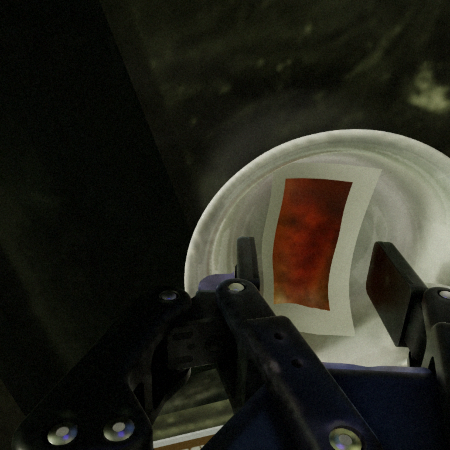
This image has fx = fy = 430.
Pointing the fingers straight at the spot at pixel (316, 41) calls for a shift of 0.1 inches right and 3.1 inches up.
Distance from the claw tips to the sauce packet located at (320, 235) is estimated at 1.3 inches.
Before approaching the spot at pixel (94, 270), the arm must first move 7.8 inches left and 6.7 inches down.
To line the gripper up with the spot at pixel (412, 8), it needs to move 1.6 inches right.
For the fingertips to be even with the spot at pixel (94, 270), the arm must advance 12.1 inches.
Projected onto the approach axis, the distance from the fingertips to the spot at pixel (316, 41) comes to 1.6 inches.
